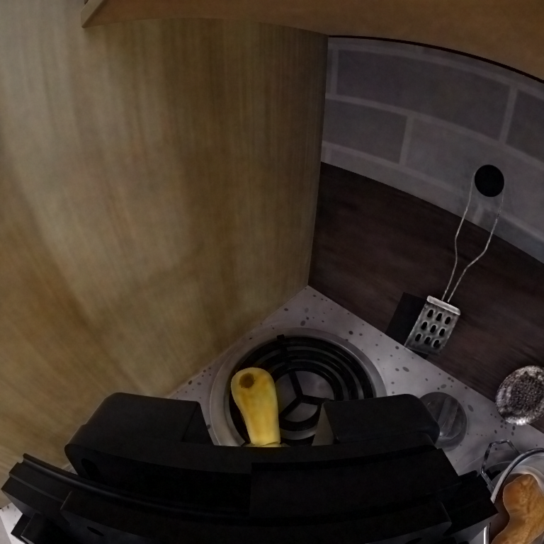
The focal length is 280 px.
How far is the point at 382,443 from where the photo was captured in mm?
34

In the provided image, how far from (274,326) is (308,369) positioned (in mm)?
62

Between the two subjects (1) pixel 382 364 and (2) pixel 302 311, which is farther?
(2) pixel 302 311

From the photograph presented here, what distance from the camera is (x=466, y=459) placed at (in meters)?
0.146

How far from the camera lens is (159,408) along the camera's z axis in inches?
1.69

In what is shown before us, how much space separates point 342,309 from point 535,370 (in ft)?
0.612

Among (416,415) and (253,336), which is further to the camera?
(253,336)

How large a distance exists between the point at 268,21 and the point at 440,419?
0.275 meters

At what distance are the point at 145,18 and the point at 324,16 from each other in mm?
75

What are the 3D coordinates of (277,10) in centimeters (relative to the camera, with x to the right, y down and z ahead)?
(0.2, -10.6, 7.9)

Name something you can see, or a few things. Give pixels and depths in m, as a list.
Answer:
- silver strainer ladle [532, 415]: 0.130 m
- knife [256, 382]: 0.159 m
- silver hanging utensil [418, 346]: 0.188 m

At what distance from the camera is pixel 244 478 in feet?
0.099

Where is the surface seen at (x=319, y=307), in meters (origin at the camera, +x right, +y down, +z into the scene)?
(0.046, 0.034, 0.271)

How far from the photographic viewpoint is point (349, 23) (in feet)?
0.307

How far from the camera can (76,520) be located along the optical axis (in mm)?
19

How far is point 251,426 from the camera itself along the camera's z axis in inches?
5.61

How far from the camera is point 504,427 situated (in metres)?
0.158

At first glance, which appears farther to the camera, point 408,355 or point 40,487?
point 408,355
